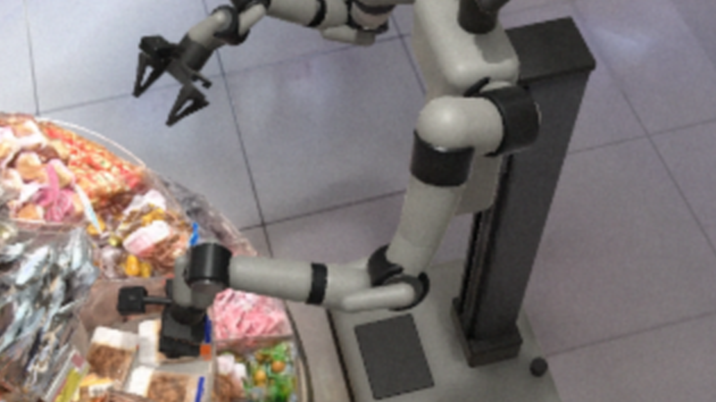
Is the spot at pixel (155, 357) or the spot at pixel (498, 332) the nearer one? Format: JSON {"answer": "spot at pixel (155, 357)"}
The spot at pixel (401, 316) is how far from the camera (feet)? Format: JSON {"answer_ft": 7.9}
depth check: the spot at pixel (203, 271) beyond the spot at pixel (128, 355)? Format: JSON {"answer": false}
Length of the straight line joining the spot at pixel (473, 48) and the spot at pixel (401, 316) (feet)? Format: JSON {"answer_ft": 3.7}
Where along the depth axis is the spot at pixel (473, 48), counting from the camera (feet)? Format: JSON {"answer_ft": 4.6}
